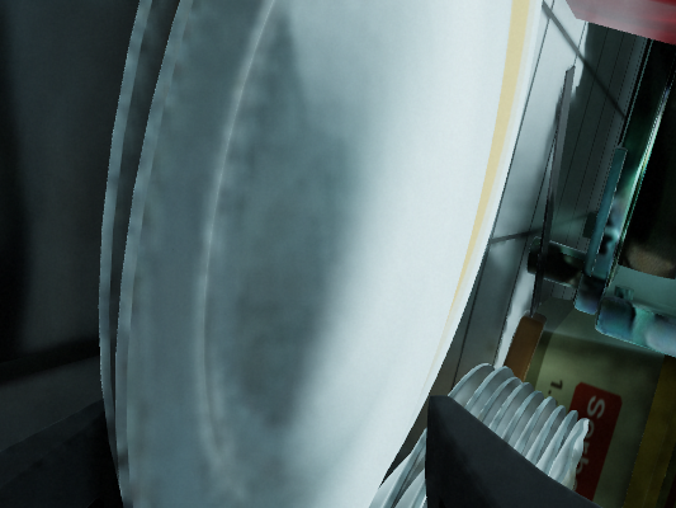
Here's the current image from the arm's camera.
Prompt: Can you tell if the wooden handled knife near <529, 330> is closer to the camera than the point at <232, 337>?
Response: No.

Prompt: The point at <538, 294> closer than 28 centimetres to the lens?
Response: No.

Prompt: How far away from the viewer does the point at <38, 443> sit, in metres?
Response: Roughly 0.082 metres from the viewpoint.

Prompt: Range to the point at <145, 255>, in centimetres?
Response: I'd say 7.8 centimetres.

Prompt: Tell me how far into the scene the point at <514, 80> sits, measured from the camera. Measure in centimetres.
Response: Looks like 24.6 centimetres.

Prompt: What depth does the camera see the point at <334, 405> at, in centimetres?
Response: The camera is 18.6 centimetres from the point at <334, 405>.

